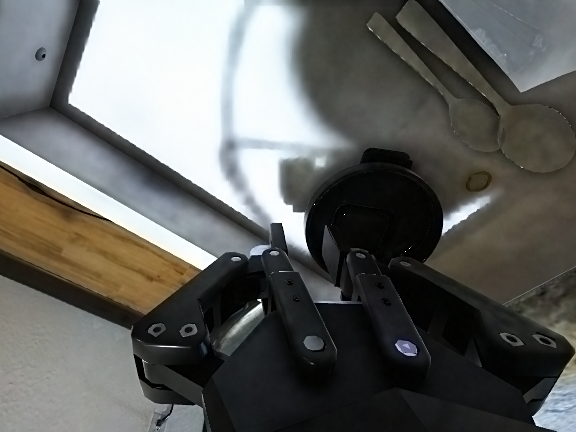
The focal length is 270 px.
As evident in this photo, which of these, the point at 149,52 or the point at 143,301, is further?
the point at 143,301

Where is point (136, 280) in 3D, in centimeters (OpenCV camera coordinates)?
(-74.3, 31.3, 121.0)

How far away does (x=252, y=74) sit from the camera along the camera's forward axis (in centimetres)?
16.6

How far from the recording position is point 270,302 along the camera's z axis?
0.106m

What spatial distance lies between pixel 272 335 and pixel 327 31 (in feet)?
0.541

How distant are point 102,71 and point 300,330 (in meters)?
0.192

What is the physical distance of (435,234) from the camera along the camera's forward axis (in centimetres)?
20.6

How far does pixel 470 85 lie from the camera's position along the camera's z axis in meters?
0.182

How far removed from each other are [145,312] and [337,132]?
150.6 centimetres

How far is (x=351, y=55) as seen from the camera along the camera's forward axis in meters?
0.167

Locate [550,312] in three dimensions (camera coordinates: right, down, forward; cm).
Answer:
(11.5, 4.3, 13.6)

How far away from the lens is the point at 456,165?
0.690 ft

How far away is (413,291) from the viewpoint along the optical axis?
0.135m

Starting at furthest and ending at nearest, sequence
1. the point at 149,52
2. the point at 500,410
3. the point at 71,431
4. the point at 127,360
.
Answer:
the point at 127,360 → the point at 71,431 → the point at 149,52 → the point at 500,410

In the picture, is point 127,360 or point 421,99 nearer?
point 421,99

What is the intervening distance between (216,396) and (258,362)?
14 mm

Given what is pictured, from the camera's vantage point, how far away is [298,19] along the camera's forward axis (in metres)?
0.154
